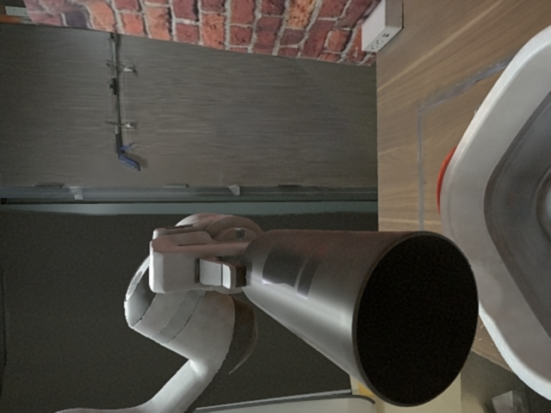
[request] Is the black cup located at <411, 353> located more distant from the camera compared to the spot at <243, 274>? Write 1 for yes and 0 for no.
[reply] 0
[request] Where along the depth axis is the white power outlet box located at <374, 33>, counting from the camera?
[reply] 94.8 centimetres.
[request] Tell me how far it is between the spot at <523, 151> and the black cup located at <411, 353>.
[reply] 24.6 centimetres.
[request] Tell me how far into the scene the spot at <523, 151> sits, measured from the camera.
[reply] 37.1 centimetres.
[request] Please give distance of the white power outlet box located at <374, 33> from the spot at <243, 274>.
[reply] 83.3 centimetres.
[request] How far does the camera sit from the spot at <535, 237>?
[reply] 38.9 centimetres.
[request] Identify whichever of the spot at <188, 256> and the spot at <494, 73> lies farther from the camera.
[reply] The spot at <494, 73>.
